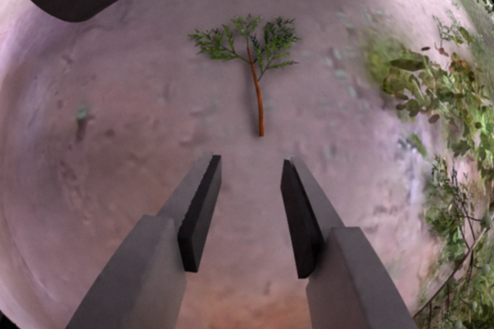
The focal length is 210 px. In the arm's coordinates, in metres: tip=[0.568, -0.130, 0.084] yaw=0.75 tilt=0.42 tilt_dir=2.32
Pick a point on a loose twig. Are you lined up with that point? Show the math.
Loose twig: pixel (261, 123)
Going straight down, the gripper lands at: (250, 168)
Error right in the picture ~ 0.006 m
Error up in the picture ~ 0.034 m
Picture right, in the arm's axes = (cos(yaw), sin(yaw)) = (cos(0.75), sin(0.75)) = (0.732, 0.682)
Picture up, in the arm's axes = (-sin(yaw), cos(yaw)) = (-0.682, 0.732)
Move = error right * picture right + error up * picture up = 0.006 * (0.732, 0.682) + 0.034 * (-0.682, 0.732) = (-0.019, 0.029) m
New position = tip + move = (0.568, -0.130) + (-0.019, 0.029) = (0.549, -0.101) m
Distance to move = sqrt((-0.019)**2 + 0.029**2) = 0.035 m
Lined up (within 0.02 m)? 0.035 >= 0.02, so no
